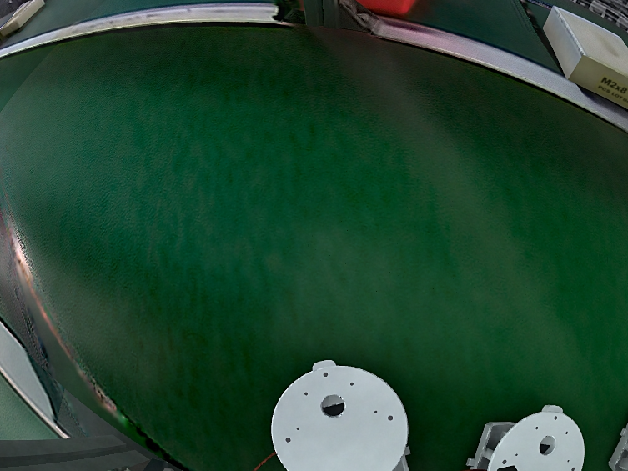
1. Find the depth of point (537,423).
12.2 cm
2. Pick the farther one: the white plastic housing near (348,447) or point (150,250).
point (150,250)
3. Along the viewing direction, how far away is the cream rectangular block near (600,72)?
23.0 cm
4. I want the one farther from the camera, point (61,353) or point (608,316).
point (61,353)
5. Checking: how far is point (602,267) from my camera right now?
17.9 cm
